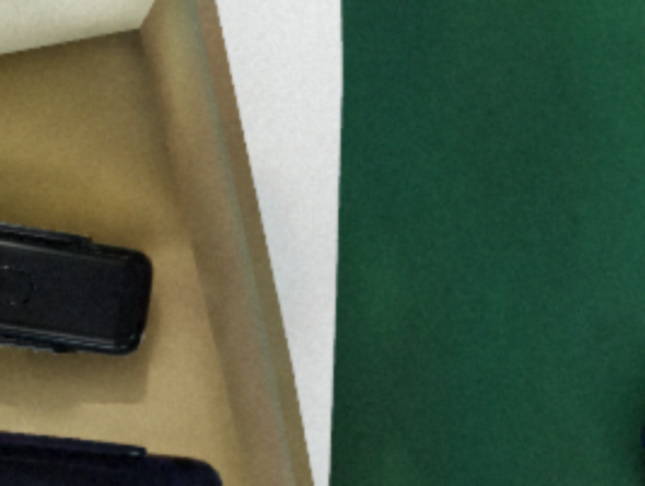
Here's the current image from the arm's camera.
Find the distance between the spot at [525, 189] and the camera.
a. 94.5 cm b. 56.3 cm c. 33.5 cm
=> c.
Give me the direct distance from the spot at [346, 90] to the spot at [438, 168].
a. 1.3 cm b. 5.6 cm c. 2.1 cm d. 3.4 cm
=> d.
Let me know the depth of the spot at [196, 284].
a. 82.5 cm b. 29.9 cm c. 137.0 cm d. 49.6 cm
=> b.
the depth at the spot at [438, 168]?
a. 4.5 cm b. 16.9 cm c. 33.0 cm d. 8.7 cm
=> c.
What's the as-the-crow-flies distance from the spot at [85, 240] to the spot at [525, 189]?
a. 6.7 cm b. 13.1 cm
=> b.
